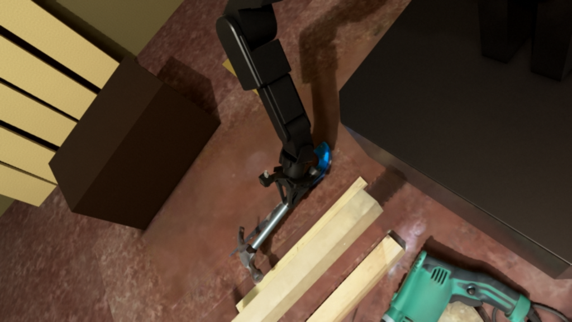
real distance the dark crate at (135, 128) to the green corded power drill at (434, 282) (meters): 1.002
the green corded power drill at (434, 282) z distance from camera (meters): 0.705
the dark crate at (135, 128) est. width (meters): 0.457
